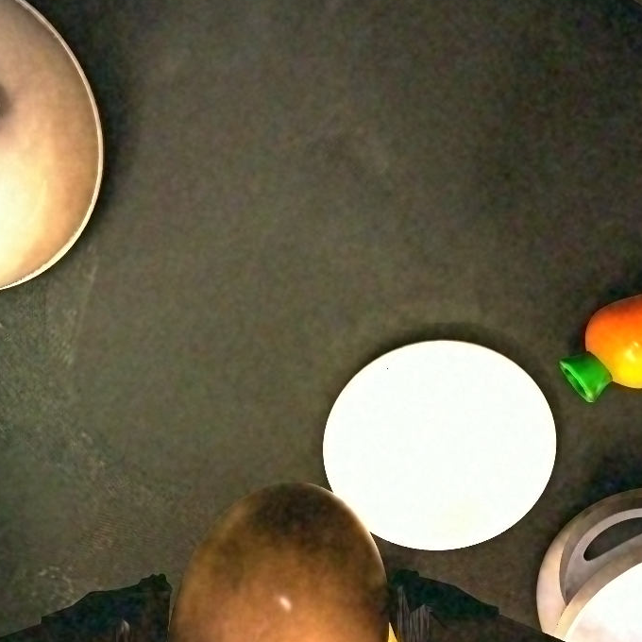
**Question:** In this picture, how far from the camera is the white saucer at (x=438, y=455)? [cm]
**Answer:** 30 cm.

**Question:** How far is the orange toy vegetable at (x=625, y=334) from me, looking through this camera? [cm]
**Answer:** 25 cm.

**Question:** the camera and pixel (x=218, y=506) less than 70 cm apart?
**Answer:** Yes.

**Question:** Can you tell how far pixel (x=565, y=433) is from the camera? [cm]
**Answer:** 30 cm.

**Question:** i need the depth for pixel (x=312, y=167)
[cm]
**Answer:** 27 cm.

**Question:** How long would a straight line from the white saucer at (x=438, y=455) to the orange toy vegetable at (x=625, y=334) be? [cm]
**Answer:** 10 cm.

**Question:** what depth is pixel (x=182, y=462) at
[cm]
**Answer:** 31 cm.

